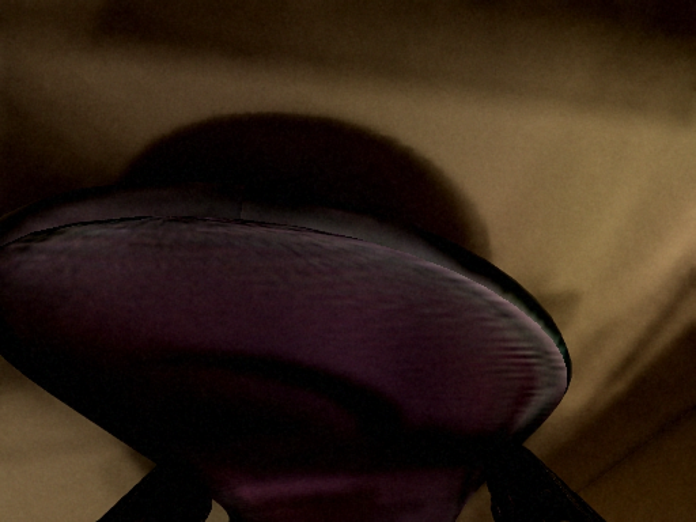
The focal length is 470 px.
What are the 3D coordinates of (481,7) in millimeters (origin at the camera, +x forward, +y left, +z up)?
(63, -18, 34)

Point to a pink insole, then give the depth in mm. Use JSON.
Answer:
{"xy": [435, 355], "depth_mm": 53}

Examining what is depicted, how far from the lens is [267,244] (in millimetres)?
36

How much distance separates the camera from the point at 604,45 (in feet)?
0.235

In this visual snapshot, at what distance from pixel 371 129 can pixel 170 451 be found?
0.061 meters

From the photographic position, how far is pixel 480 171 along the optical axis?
0.083 m

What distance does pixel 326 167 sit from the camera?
0.244ft

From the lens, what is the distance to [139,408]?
0.062 metres

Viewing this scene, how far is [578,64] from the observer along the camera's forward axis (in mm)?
73

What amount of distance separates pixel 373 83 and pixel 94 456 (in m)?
0.111

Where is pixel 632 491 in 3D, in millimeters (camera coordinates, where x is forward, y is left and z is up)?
(247, -151, -122)

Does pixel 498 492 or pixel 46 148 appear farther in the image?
pixel 498 492

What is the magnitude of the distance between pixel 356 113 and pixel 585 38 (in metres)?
0.036

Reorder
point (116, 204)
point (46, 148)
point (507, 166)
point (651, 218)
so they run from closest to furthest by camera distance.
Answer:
point (116, 204) < point (46, 148) < point (507, 166) < point (651, 218)

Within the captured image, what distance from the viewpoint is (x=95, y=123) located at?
2.38 inches

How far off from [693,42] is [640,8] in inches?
0.57

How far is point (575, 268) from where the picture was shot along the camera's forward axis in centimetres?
11.2

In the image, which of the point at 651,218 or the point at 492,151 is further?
the point at 651,218
